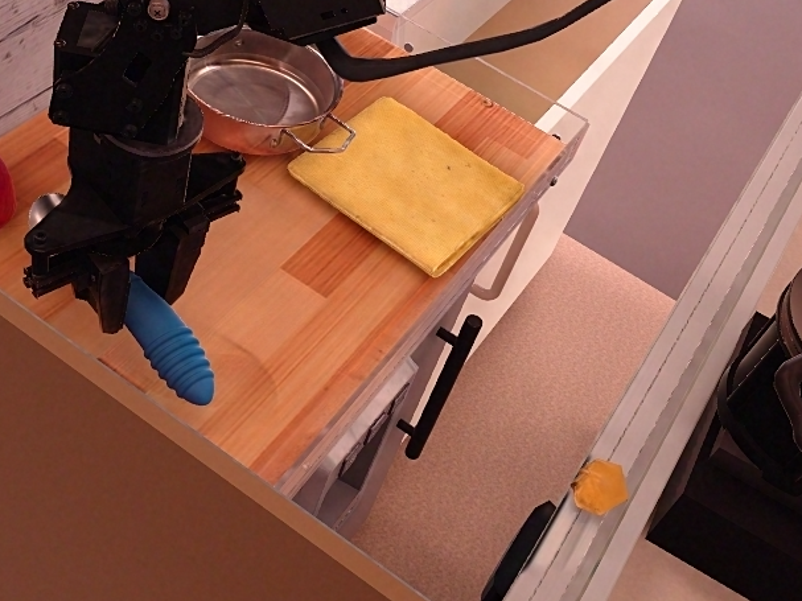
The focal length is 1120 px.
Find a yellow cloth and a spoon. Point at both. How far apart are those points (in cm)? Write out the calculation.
Yellow cloth: pixel (422, 171), depth ≈ 65.5 cm
Spoon: pixel (156, 326), depth ≈ 47.0 cm
Offset across the image ≈ 14.7 cm
Depth offset = 65.5 - 47.0 = 18.5 cm
Total distance = sqrt(offset across the image^2 + depth offset^2) = sqrt(14.7^2 + 18.5^2) = 23.6 cm
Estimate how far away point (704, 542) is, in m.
0.56
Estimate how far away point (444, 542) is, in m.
1.09
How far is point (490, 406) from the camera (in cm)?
121.9
